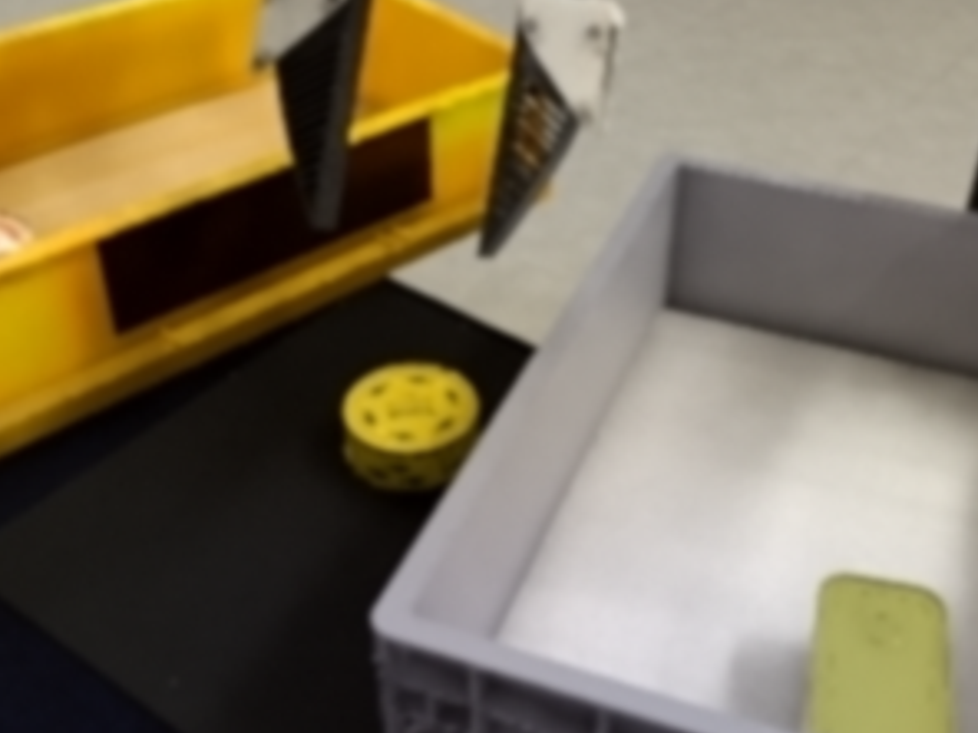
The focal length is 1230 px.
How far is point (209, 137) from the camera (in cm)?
95.0
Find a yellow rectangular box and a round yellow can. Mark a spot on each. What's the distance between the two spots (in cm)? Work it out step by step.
Yellow rectangular box: at (183, 285), depth ~ 71.8 cm
Round yellow can: at (391, 430), depth ~ 65.5 cm
Difference in the image plane ~ 15.3 cm
Depth difference = 71.8 - 65.5 = 6.3 cm
Total distance = sqrt(difference in the image plane**2 + depth difference**2) = sqrt(15.3**2 + 6.3**2) = 16.5 cm
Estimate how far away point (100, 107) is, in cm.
91.3
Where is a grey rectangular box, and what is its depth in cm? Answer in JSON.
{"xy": [437, 648], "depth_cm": 44.2}
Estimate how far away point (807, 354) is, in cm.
76.2
